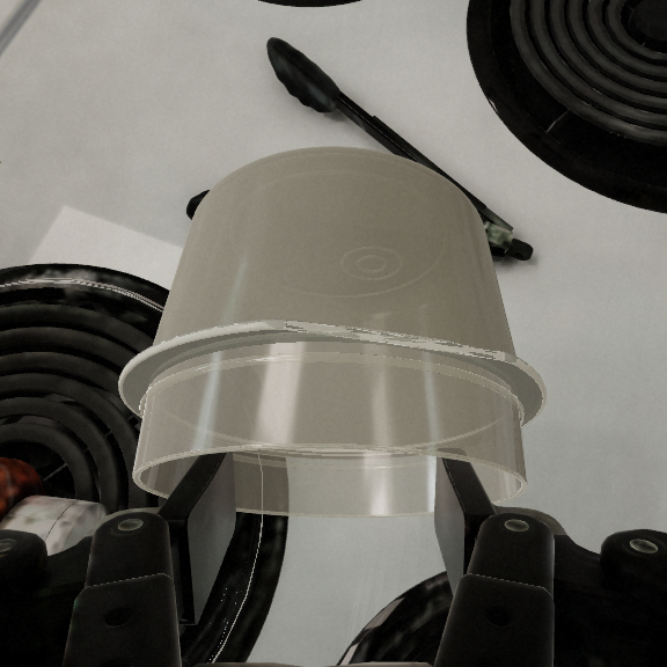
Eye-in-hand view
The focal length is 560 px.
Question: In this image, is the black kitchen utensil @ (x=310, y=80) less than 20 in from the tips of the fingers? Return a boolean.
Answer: True

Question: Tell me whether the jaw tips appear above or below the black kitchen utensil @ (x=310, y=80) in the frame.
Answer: Below

